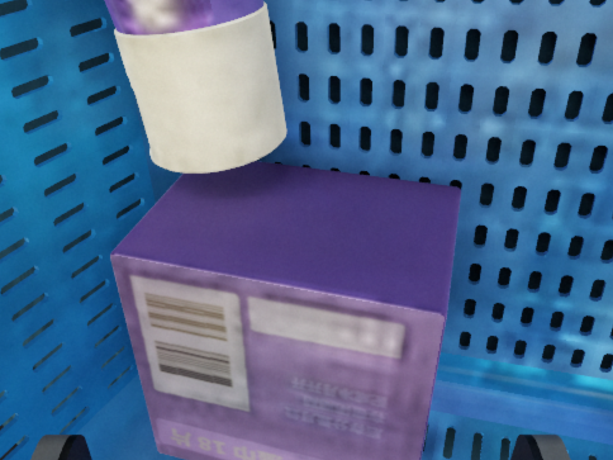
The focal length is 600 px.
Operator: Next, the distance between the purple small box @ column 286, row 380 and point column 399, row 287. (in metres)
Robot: About 0.034 m
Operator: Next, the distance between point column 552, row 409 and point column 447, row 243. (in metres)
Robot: About 0.078 m
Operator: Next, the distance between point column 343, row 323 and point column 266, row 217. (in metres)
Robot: About 0.032 m
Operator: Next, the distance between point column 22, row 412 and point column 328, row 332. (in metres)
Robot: About 0.077 m
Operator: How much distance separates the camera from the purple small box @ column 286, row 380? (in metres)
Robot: About 0.127 m
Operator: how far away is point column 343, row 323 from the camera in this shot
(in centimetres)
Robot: About 11.4 cm
